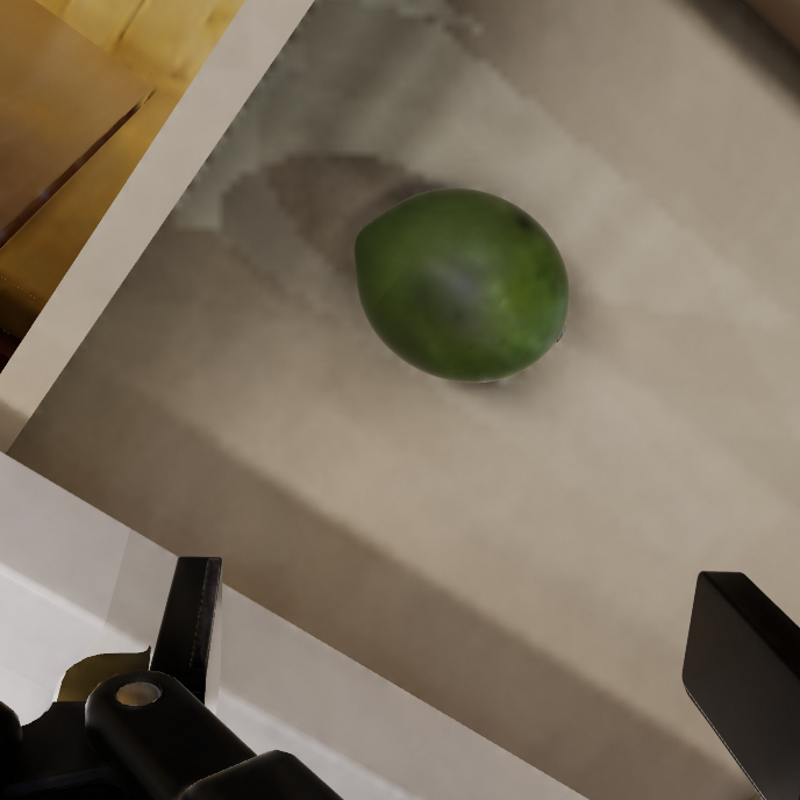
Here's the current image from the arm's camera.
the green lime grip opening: 2.5in
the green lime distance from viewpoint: 11.0in
